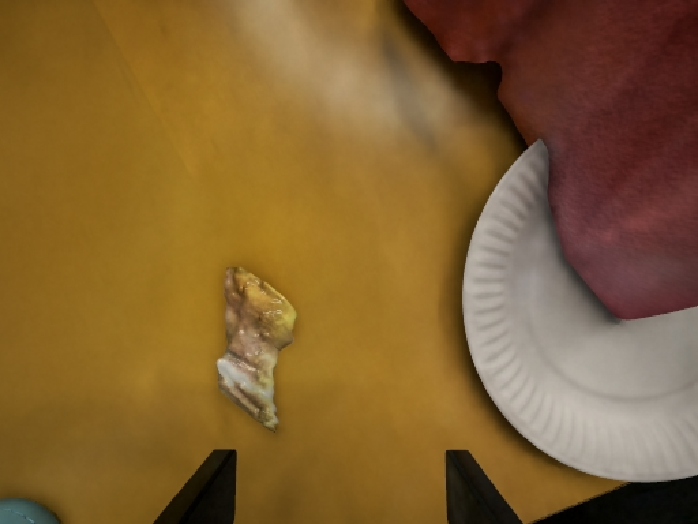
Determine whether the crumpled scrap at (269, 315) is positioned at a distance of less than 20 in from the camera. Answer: yes
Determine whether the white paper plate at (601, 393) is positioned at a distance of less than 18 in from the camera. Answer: yes
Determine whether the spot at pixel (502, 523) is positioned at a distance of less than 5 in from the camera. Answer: yes
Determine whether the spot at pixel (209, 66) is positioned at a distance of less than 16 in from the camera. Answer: yes
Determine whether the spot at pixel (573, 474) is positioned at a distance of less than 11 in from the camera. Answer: yes
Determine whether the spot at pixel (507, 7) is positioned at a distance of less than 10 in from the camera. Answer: yes
